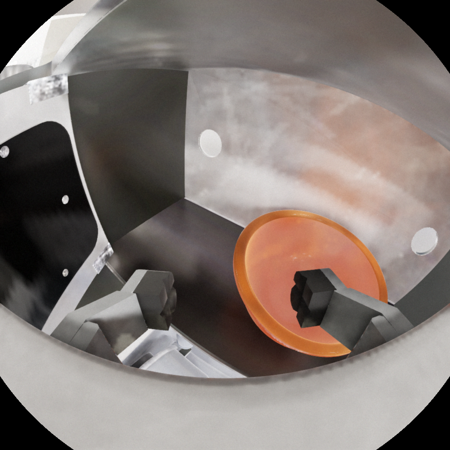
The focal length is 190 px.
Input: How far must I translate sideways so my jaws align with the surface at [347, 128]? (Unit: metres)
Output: Roughly 0.082m to the right.
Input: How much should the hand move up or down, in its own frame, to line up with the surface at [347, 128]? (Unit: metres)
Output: It's 0.080m up in the gripper's frame.
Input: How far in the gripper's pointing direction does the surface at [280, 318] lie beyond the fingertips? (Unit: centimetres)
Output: I'd say 3.1cm.
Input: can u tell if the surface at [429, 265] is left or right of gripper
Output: That's right.
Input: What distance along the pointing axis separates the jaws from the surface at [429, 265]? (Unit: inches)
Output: I'd say 0.6in.
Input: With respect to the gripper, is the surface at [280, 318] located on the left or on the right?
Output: Hmm, right.
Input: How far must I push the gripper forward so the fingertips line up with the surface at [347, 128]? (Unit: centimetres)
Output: Around 5.3cm to go.
